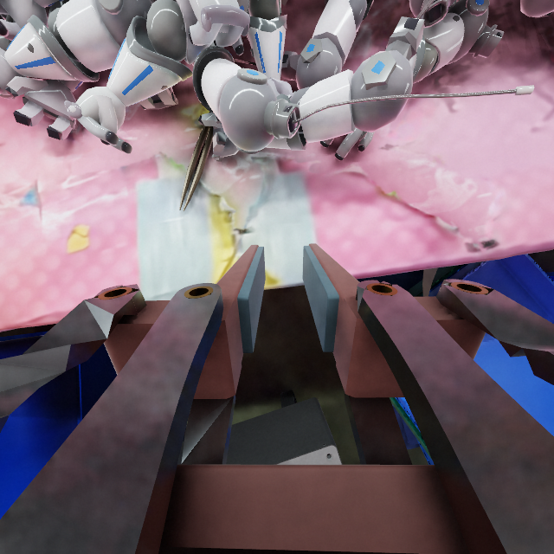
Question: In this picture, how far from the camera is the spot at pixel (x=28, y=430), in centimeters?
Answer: 41.0 cm from the camera.

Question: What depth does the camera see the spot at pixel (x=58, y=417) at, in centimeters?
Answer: Roughly 46.4 cm.

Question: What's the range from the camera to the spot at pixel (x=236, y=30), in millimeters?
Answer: I'd say 115 mm.

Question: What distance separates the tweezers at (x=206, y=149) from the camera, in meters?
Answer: Looks like 0.166 m.

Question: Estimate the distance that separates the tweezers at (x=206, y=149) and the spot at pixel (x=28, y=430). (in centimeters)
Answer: Estimated: 66.1 cm.

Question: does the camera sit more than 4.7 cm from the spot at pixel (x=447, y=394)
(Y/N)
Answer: N

